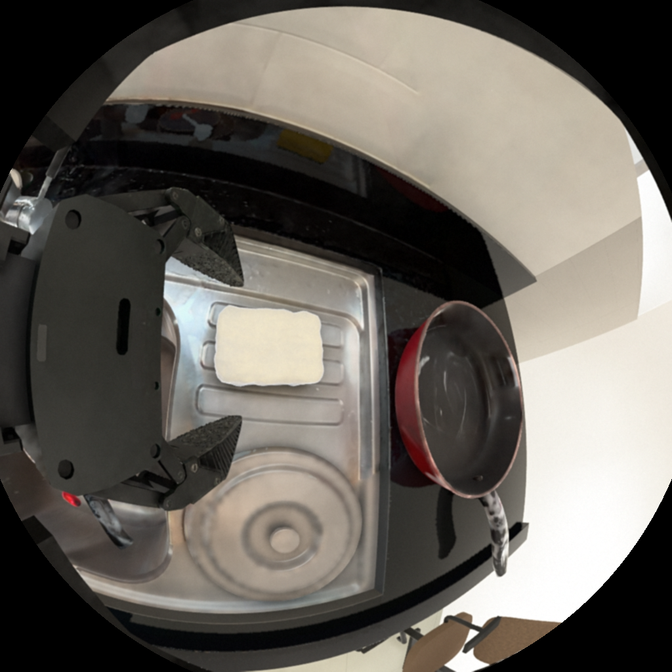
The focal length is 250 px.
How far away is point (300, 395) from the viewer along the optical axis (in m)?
0.257

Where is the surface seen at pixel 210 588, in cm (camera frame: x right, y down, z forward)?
(-12.7, 25.6, 13.8)

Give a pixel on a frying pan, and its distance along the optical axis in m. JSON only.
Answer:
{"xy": [477, 410], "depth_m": 0.337}

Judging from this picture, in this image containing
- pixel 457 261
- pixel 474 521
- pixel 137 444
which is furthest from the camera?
pixel 457 261

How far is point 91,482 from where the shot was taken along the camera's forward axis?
35 mm

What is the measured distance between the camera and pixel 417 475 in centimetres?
25.7

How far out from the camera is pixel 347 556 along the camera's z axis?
205 mm

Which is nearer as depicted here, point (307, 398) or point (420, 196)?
point (307, 398)

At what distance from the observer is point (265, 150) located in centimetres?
22.8

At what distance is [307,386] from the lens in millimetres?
264

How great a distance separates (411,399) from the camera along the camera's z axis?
0.229m

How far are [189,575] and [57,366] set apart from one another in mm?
265

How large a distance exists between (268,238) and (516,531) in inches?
26.76

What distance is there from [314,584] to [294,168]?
0.480 meters

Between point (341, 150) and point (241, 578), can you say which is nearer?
point (241, 578)

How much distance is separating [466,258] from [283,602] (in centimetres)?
57.8

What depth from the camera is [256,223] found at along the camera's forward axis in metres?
0.266

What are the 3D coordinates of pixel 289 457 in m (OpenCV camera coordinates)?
(-0.045, 0.117, 0.222)

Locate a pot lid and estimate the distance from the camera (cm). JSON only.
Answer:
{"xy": [245, 541], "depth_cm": 17.1}
